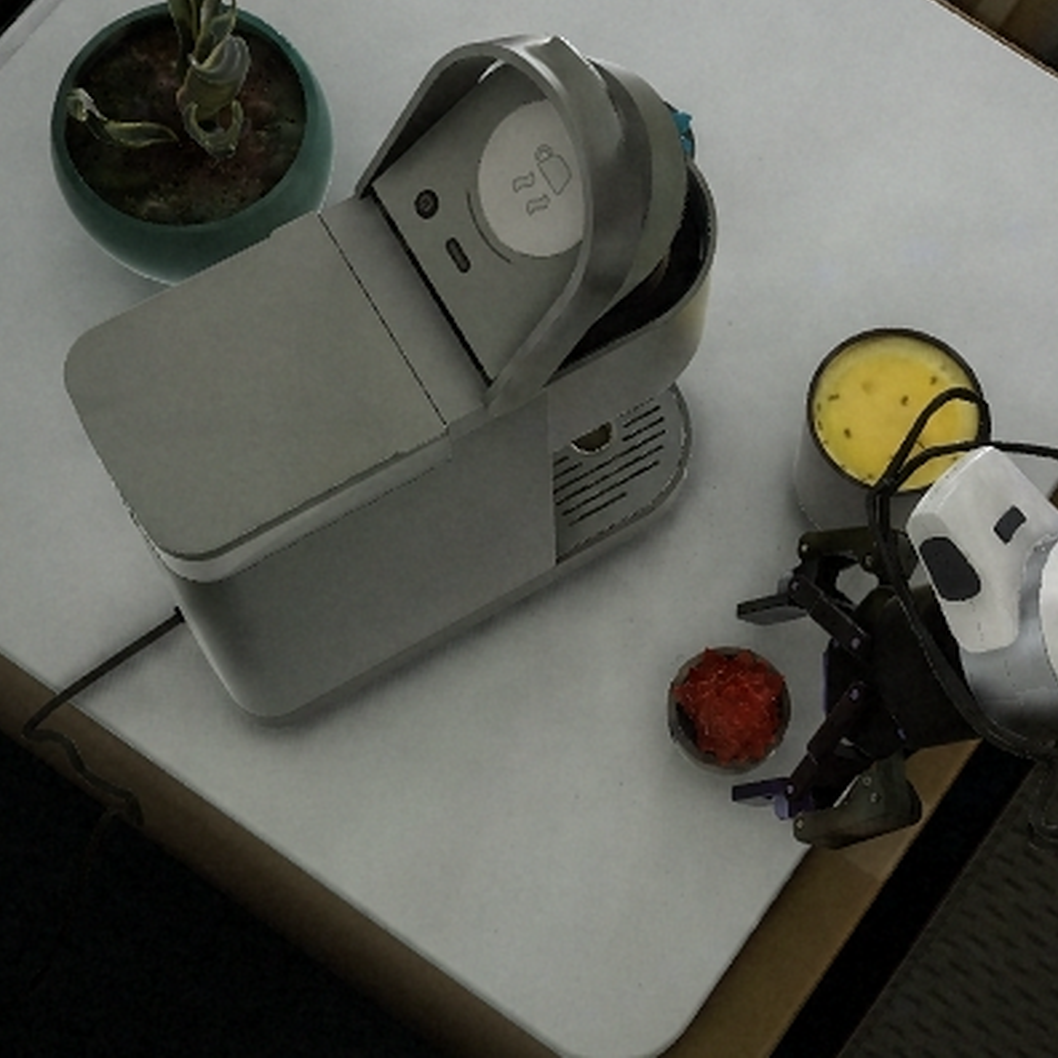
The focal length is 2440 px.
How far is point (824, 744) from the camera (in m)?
1.14
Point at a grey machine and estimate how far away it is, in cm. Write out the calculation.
Location: (313, 530)
Edges: (163, 575), (696, 165)
Apparent span = sqrt((696 - 163)^2 + (575 - 165)^2) = 672 px
Real span: about 26.7 cm
Depth = focal length * real span / apparent span = 2440 * 26.7 / 672 = 96.9 cm
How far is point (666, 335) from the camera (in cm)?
103.5
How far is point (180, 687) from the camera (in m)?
1.24
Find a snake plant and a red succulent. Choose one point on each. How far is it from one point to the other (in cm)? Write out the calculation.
Snake plant: at (201, 118), depth: about 119.8 cm
Red succulent: at (733, 690), depth: about 118.2 cm
Difference in the image plane: about 38.2 cm
Depth difference = 119.8 - 118.2 = 1.6 cm
Straight-line distance = sqrt(difference in the image plane^2 + depth difference^2) = sqrt(38.2^2 + 1.6^2) = 38.2 cm
